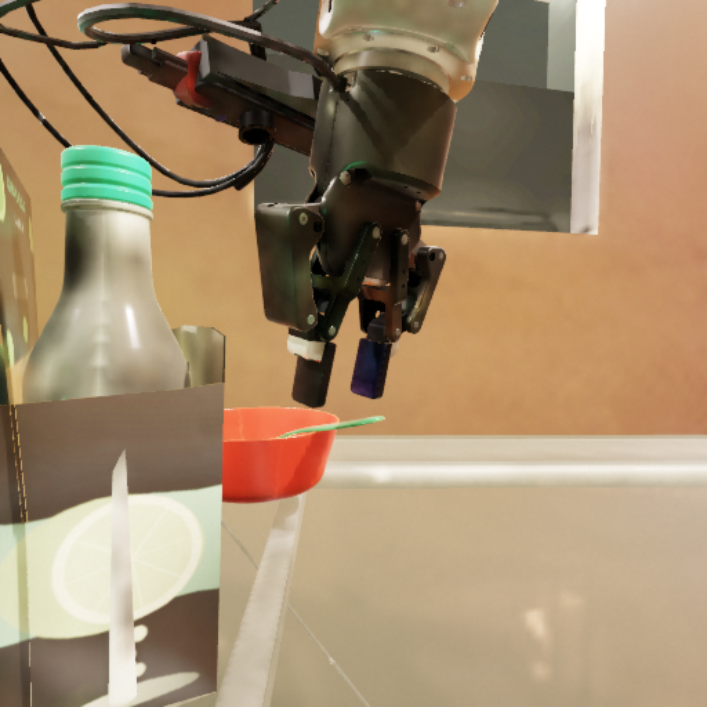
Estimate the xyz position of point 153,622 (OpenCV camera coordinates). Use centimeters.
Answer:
(-5.9, 7.9, 13.9)

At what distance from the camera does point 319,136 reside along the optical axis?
245mm

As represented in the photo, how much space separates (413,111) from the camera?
0.229 m

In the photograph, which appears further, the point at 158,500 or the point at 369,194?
the point at 369,194

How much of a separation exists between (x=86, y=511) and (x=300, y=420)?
0.266 metres

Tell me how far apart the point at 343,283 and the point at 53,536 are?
166 mm

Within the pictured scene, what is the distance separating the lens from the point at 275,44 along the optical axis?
0.616 ft

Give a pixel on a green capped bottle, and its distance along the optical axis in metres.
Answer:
(113,351), 0.133 metres

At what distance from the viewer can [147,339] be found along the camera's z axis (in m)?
0.140

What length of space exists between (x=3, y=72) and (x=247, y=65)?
7.16 inches

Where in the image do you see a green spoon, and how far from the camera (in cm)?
(326, 425), 30.0 cm

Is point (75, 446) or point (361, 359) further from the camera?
point (361, 359)

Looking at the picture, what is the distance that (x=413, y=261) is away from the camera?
12.06 inches

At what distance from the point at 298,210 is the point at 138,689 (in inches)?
7.25

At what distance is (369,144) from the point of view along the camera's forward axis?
0.229m

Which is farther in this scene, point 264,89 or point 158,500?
point 264,89

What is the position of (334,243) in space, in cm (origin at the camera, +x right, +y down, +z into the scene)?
(-1.0, -5.7, 24.4)

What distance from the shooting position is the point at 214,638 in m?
0.146

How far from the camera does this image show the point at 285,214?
0.213 metres
